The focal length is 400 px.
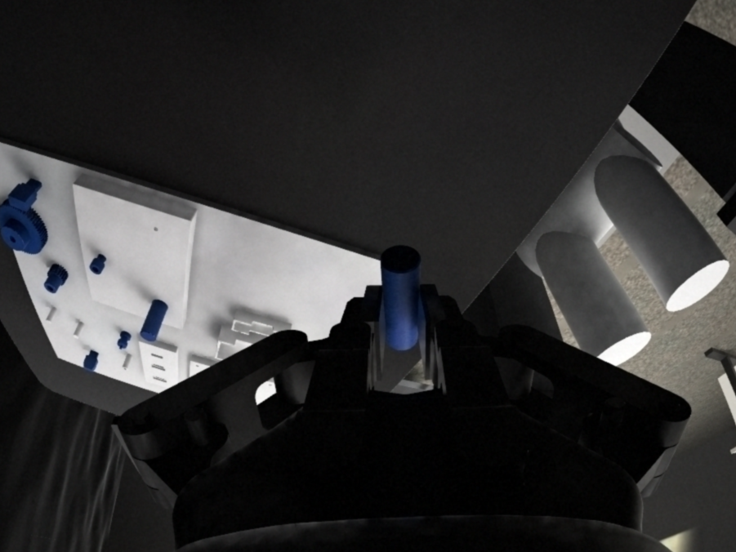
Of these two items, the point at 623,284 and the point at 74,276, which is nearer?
the point at 74,276

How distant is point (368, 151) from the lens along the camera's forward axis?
24.5cm

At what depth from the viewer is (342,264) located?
1.027 ft

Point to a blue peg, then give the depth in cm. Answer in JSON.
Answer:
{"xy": [145, 331], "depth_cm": 30.6}

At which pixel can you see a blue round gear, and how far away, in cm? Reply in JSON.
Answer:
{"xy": [29, 229], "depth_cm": 26.9}

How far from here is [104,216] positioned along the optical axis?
25.7cm

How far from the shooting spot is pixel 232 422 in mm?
89

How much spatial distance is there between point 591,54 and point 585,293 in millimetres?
391

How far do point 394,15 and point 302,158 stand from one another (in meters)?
0.109

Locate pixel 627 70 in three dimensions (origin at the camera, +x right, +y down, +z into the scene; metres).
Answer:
(0.162, -0.130, 0.187)

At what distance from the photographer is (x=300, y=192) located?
26.9 cm

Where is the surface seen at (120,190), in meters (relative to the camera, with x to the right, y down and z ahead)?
(-0.184, -0.062, 0.250)

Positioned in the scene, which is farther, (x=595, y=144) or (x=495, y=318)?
(x=495, y=318)

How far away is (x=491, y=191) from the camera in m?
0.265

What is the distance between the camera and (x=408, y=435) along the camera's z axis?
71mm

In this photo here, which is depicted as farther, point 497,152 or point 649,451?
point 497,152

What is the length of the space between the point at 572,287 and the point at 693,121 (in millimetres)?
293

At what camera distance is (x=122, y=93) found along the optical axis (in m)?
0.207
